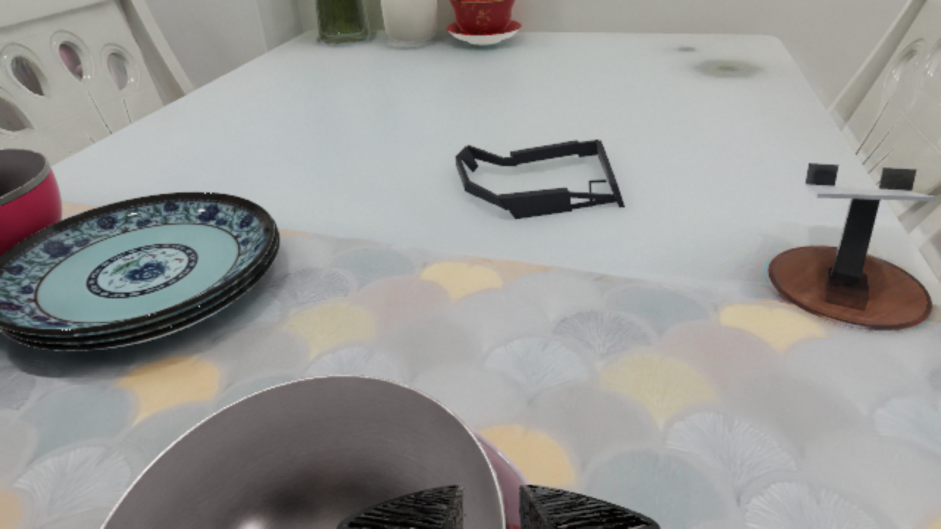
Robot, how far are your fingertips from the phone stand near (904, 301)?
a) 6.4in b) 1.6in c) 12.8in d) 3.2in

c)

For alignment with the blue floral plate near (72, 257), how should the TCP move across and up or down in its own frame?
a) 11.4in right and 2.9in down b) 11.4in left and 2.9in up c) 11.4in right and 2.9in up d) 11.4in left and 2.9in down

b)

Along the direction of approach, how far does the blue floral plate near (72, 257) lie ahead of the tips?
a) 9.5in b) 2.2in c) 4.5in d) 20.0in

a)

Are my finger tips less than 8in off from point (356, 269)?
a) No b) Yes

a)

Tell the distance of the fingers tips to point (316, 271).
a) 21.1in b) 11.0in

b)

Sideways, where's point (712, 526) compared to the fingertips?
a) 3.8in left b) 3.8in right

b)

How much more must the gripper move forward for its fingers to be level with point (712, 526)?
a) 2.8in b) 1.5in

a)

